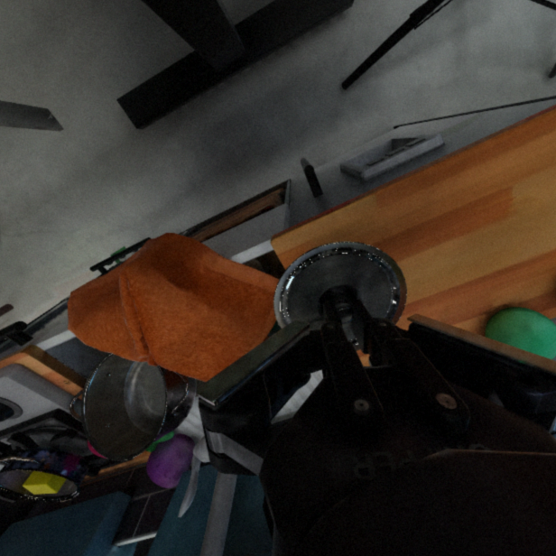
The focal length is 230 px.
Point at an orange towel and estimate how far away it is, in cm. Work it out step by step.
Pixel: (180, 332)
Edge pixels: (154, 365), (194, 239)
Size in pixels = √((194 - 154)² + (365 - 239)²) = 132 px
True size ≈ 14.1 cm
Distance from the camera = focal length × true size / size in pixels = 230 × 14.1 / 132 = 24.6 cm
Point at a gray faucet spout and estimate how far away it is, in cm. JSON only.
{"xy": [225, 492], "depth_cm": 25.2}
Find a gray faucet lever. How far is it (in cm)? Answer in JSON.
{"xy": [201, 449], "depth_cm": 29.7}
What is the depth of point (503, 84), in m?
0.64
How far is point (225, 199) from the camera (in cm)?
73.9
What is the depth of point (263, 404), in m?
0.07
